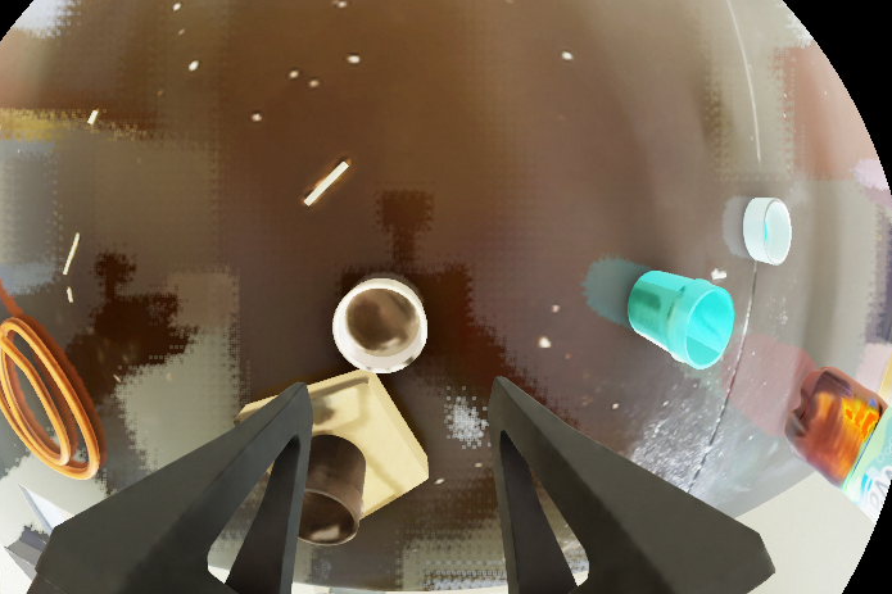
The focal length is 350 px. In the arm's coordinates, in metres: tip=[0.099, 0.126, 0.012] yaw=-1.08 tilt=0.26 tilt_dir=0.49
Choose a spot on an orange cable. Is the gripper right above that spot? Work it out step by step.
Orange cable: at (49, 404)
Where the gripper would land: (401, 343)
Error right in the picture ≈ -0.257 m
Error up in the picture ≈ -0.048 m
Picture right, in the arm's axes = (cos(yaw), sin(yaw)) = (cos(-1.08), sin(-1.08)) = (0.471, -0.882)
Picture up, in the arm's axes = (-sin(yaw), cos(yaw)) = (0.882, 0.471)
Move = error right × picture right + error up × picture up = -0.257 × (0.471, -0.882) + (-0.048) × (0.882, 0.471) = (-0.163, 0.204) m
New position = tip + move = (0.099, 0.126) + (-0.163, 0.204) = (-0.064, 0.330) m
Distance to move = √((-0.163)² + 0.204²) = 0.261 m
Lined up (within 0.02 m)? 0.261 ≥ 0.02, so no
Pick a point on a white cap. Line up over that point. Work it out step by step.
White cap: at (366, 339)
Where the gripper would land: (401, 343)
Error right in the picture ≈ -0.014 m
Error up in the picture ≈ 0.001 m
Picture right, in the arm's axes = (cos(yaw), sin(yaw)) = (cos(-1.08), sin(-1.08)) = (0.471, -0.882)
Picture up, in the arm's axes = (-sin(yaw), cos(yaw)) = (0.882, 0.471)
Move = error right × picture right + error up × picture up = -0.014 × (0.471, -0.882) + 0.001 × (0.882, 0.471) = (-0.006, 0.013) m
New position = tip + move = (0.099, 0.126) + (-0.006, 0.013) = (0.093, 0.139) m
Distance to move = √((-0.006)² + 0.013²) = 0.014 m
Lined up before the move (within 0.02 m)? 0.014 < 0.02, so yes
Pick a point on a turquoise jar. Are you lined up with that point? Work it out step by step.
Turquoise jar: at (705, 314)
Where the gripper would land: (401, 343)
Error right in the picture ≈ 0.133 m
Error up in the picture ≈ 0.021 m
Picture right, in the arm's axes = (cos(yaw), sin(yaw)) = (cos(-1.08), sin(-1.08)) = (0.471, -0.882)
Picture up, in the arm's axes = (-sin(yaw), cos(yaw)) = (0.882, 0.471)
Move = error right × picture right + error up × picture up = 0.133 × (0.471, -0.882) + 0.021 × (0.882, 0.471) = (0.081, -0.107) m
New position = tip + move = (0.099, 0.126) + (0.081, -0.107) = (0.180, 0.019) m
Distance to move = √(0.081² + (-0.107)²) = 0.134 m
Lined up (within 0.02 m)? 0.134 ≥ 0.02, so no
